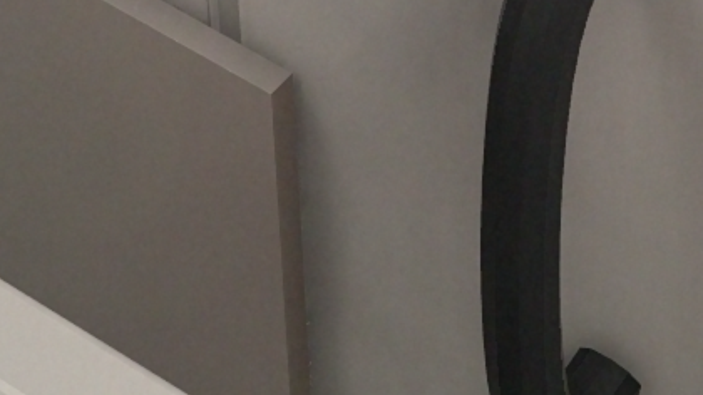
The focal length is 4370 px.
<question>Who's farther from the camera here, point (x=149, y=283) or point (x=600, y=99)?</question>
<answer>point (x=149, y=283)</answer>
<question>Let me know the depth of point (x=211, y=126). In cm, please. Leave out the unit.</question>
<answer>52.7</answer>
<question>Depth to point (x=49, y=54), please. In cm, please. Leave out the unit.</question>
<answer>54.0</answer>
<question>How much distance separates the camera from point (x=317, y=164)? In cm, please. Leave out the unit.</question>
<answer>52.6</answer>
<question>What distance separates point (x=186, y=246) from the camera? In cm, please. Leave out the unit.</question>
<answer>55.0</answer>
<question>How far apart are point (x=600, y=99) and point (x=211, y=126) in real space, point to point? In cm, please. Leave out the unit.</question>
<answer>6.5</answer>
